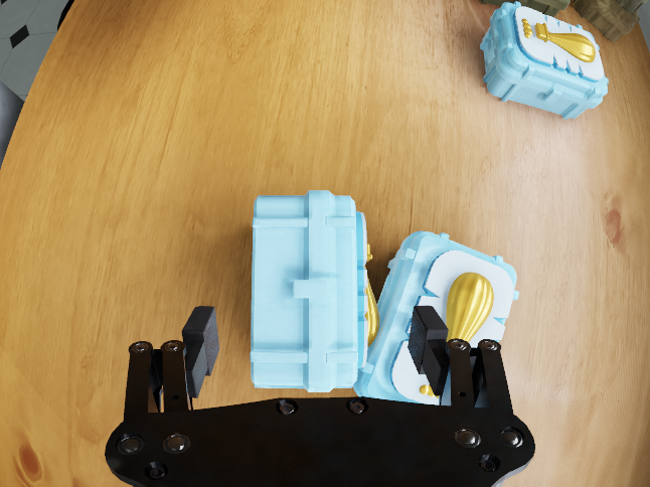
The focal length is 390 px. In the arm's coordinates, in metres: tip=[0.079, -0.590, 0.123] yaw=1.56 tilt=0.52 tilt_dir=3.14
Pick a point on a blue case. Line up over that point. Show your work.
Blue case: pixel (328, 337)
Spot straight below the gripper: (312, 327)
Error right in the picture ≈ 0.007 m
Error up in the picture ≈ -0.004 m
Picture right, in the arm's axes = (cos(yaw), sin(yaw)) = (cos(1.56), sin(1.56)) = (0.011, 1.000)
Picture up, in the arm's axes = (-sin(yaw), cos(yaw)) = (-1.000, 0.011)
Move = error right × picture right + error up × picture up = 0.007 × (0.011, 1.000) + (-0.004) × (-1.000, 0.011) = (0.004, 0.007) m
Goal = tip + move = (0.079, -0.590) + (0.004, 0.007) = (0.083, -0.583) m
Distance to move = √(0.004² + 0.007²) = 0.008 m
Lined up to begin with (within 0.02 m)? 0.008 < 0.02, so yes
